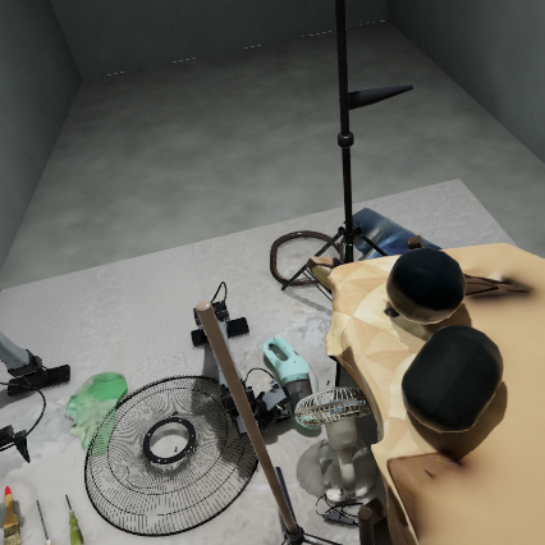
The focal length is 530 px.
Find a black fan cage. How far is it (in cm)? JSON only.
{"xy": [146, 452], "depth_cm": 152.7}
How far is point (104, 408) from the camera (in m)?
1.67
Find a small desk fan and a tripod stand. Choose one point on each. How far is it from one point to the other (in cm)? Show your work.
Small desk fan: pixel (348, 471), depth ~ 137.6 cm
Tripod stand: pixel (288, 514), depth ~ 117.9 cm
Difference in the image plane ~ 15.2 cm
Depth difference = 137.6 - 117.9 = 19.7 cm
Distance = sqrt(difference in the image plane**2 + depth difference**2) = sqrt(15.2**2 + 19.7**2) = 24.9 cm
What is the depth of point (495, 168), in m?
2.41
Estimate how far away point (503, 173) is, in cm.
238.0
